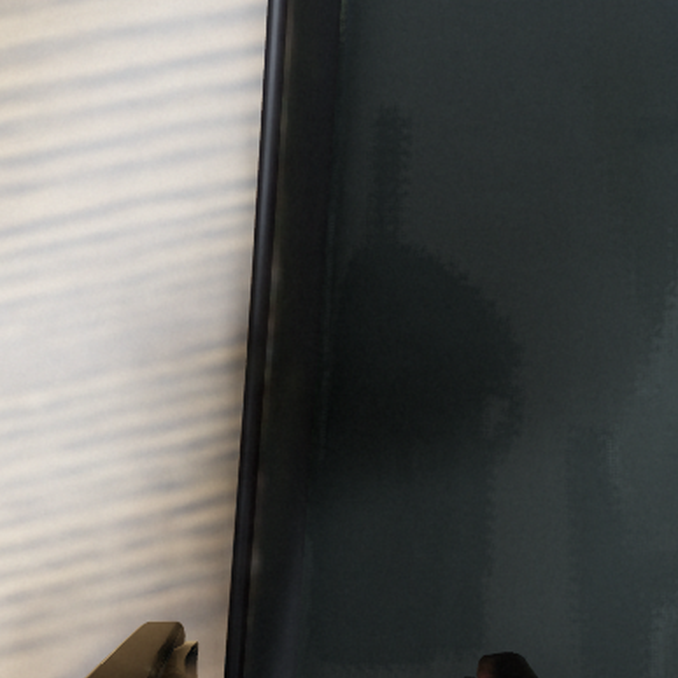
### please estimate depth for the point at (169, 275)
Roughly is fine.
6in

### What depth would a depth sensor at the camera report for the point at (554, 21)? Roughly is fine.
5in

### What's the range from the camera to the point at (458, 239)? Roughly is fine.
5in

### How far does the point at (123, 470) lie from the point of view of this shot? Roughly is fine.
6in

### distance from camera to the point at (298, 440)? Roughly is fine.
5in

